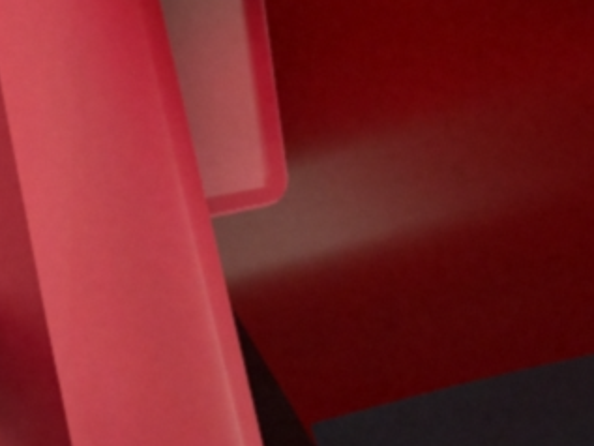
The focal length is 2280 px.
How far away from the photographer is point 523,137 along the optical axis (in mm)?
236

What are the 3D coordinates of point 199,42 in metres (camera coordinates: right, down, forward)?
(-0.007, -0.013, 0.170)

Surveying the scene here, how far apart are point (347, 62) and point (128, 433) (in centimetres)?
7.8

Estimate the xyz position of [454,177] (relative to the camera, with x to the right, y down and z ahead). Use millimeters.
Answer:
(16, -5, 233)

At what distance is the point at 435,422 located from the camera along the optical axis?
0.670 ft

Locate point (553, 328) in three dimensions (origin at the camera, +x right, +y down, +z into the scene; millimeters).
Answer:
(26, 11, 236)

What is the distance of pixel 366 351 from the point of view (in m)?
0.229

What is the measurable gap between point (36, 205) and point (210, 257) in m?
0.012

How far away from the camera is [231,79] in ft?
0.562

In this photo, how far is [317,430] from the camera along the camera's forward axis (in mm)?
201

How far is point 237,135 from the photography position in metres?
0.172

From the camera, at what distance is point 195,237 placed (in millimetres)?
153

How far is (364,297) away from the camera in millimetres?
230

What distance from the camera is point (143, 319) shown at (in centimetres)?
15.4
